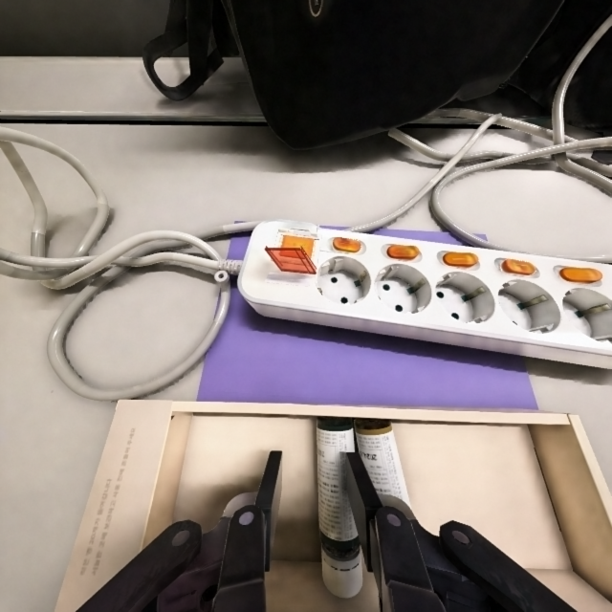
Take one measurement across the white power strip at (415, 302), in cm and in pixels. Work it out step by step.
Actual span ~ 7.8 cm
Endpoints: (410, 338), (424, 241)
Span in the image = sqrt((424 - 410)**2 + (338 - 241)**2) = 98 px
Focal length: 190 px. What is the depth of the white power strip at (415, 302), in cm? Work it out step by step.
Distance = focal length * actual span / span in the image = 190 * 7.8 / 98 = 15.1 cm
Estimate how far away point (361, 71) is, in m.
0.16
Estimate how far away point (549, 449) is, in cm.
12.7
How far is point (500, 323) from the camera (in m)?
0.13
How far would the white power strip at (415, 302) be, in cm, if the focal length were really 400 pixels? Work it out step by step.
Distance = focal length * actual span / span in the image = 400 * 7.8 / 98 = 31.8 cm
